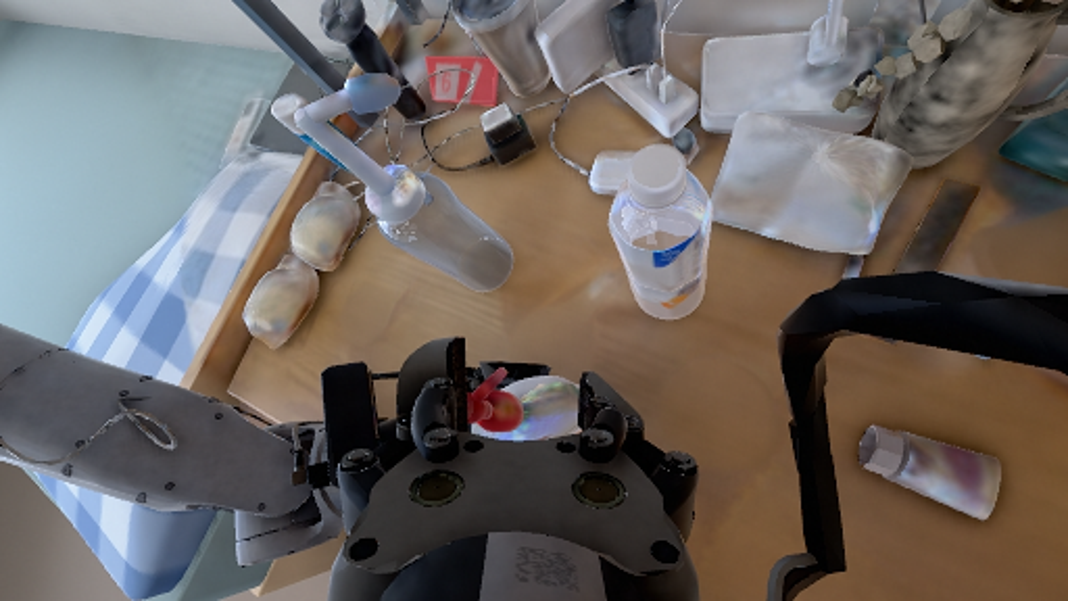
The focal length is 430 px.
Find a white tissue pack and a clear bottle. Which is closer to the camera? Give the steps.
White tissue pack: at (774, 188), depth: about 34.8 cm
Clear bottle: at (670, 241), depth: about 24.2 cm
Depths: 24.2 < 34.8
Closer: clear bottle
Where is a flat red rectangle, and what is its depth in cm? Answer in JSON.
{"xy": [489, 82], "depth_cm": 53.6}
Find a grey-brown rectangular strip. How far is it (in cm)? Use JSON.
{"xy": [920, 253], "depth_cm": 34.7}
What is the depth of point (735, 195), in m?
0.358
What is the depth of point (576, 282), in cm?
43.7
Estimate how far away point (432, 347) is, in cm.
16.5
